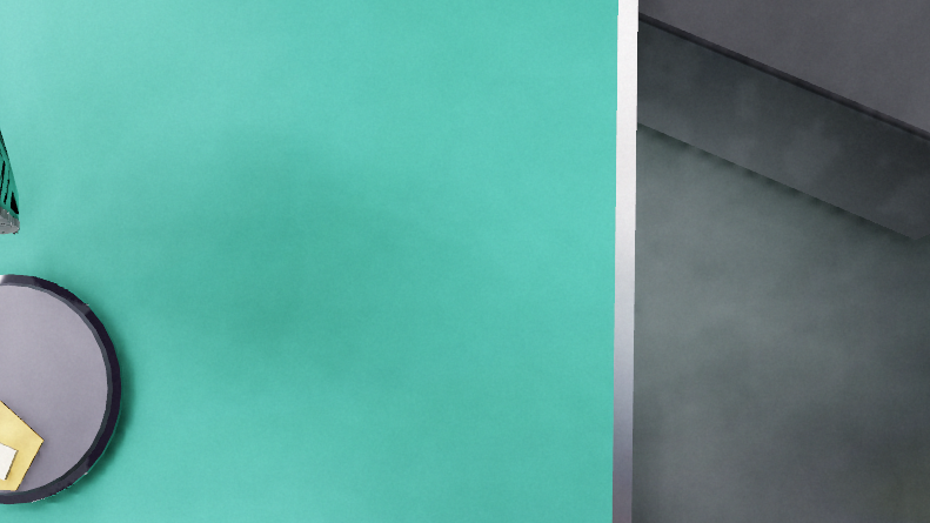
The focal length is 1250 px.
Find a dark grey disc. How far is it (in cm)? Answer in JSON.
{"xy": [6, 353], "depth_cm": 19.9}
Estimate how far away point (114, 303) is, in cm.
20.2
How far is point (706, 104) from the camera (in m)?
0.776
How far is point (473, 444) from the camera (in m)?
0.196
